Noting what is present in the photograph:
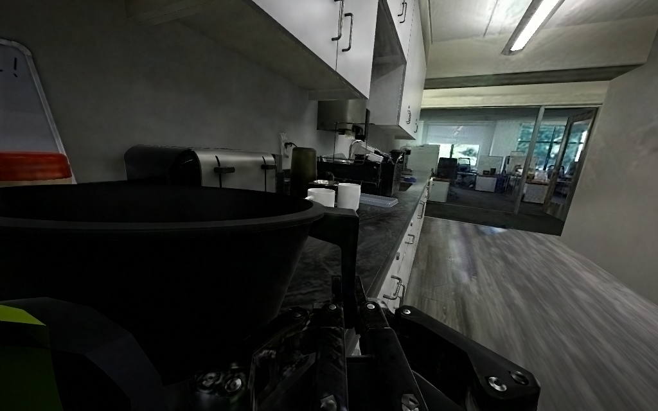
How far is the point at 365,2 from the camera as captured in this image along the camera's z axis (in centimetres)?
87.8

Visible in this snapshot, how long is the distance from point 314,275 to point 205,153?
1.075ft

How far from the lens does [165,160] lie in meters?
0.438

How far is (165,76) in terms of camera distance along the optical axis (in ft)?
1.946

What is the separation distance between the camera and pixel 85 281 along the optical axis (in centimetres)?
7.3

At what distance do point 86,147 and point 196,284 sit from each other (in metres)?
0.625

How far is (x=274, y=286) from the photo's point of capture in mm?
123

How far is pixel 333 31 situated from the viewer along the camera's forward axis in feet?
2.280

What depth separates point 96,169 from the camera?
0.500m

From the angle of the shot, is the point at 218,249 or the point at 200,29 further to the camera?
the point at 200,29

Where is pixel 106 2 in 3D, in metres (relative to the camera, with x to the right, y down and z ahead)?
(-0.463, -0.423, 0.475)

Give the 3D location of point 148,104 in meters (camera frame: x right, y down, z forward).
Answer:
(-0.451, -0.253, 0.569)

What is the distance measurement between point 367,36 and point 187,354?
1179 mm

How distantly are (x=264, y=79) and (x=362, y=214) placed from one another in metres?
0.666

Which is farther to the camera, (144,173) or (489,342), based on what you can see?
(489,342)

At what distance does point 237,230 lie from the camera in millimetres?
82

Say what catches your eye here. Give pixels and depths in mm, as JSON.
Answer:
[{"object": "gray tray", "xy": [391, 200], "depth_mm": 1019}, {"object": "black dish rack", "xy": [364, 176], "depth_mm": 1105}]

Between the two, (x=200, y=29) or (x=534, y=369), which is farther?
(x=534, y=369)
